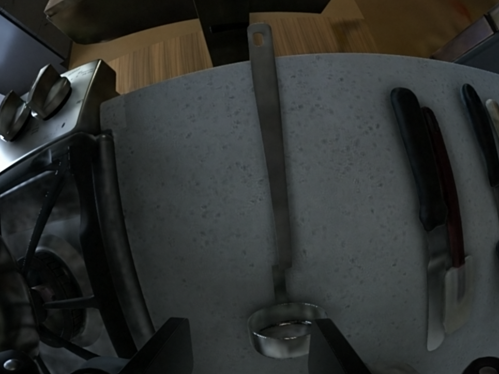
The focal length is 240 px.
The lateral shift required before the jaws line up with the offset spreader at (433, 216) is 6 inches to the right.
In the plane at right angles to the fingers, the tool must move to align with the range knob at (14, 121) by 10 inches to the left and 6 inches up.
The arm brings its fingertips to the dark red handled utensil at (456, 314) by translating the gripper 9 inches to the right, 3 inches down and 5 inches forward.
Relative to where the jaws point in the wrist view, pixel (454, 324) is 3 inches down.
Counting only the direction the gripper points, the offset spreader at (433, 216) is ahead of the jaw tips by 4 inches.
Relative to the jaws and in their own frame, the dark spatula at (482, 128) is 10 inches to the right, 5 inches up and 3 inches forward.
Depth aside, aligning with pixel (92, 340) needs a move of 8 inches to the left and 4 inches down.
